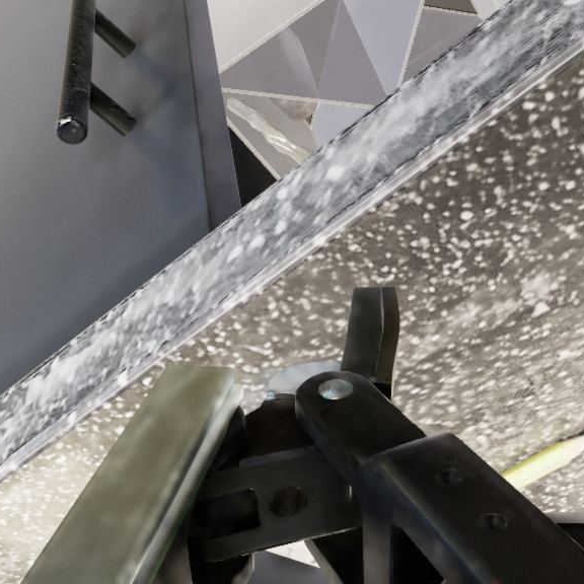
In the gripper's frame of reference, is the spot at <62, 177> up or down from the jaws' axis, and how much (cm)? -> down 3.7
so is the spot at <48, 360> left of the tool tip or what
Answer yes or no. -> yes
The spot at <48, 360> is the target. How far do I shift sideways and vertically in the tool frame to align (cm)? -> left 14.3, then down 5.6
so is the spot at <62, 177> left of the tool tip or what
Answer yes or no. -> yes
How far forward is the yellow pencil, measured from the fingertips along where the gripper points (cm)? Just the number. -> 9.1
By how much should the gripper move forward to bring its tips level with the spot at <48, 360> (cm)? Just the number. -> 7.8
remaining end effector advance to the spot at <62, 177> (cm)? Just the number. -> 21.4
